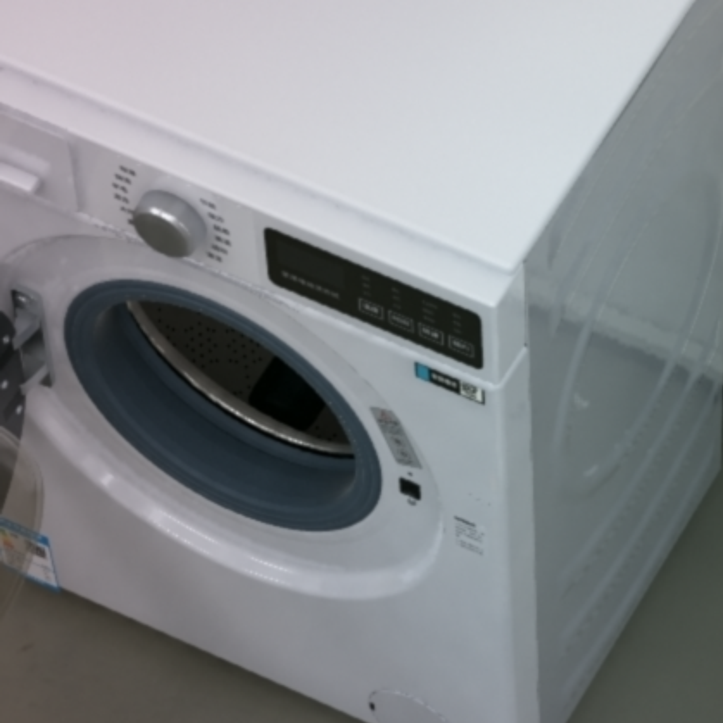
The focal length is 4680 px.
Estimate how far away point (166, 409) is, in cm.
442.3
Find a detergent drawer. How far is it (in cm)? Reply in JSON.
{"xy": [42, 150], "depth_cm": 404.7}
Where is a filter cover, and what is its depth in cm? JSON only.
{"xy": [423, 720], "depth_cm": 453.0}
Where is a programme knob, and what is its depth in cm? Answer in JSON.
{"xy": [180, 232], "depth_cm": 400.0}
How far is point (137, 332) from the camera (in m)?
4.417
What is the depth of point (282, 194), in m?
3.971
